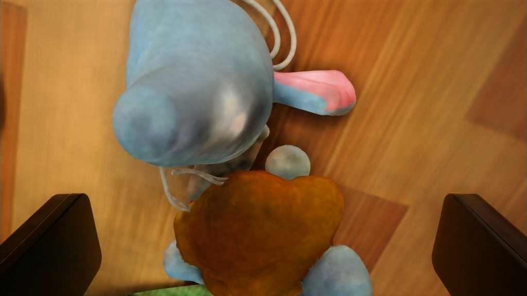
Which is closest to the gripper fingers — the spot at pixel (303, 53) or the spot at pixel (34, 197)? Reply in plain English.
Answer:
Go with the spot at pixel (303, 53).
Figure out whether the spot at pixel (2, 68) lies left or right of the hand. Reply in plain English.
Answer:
I'm going with left.
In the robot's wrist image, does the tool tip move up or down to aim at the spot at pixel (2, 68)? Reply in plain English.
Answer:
Move the hand up.
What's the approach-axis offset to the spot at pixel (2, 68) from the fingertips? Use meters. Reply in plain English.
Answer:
0.012 m or so.
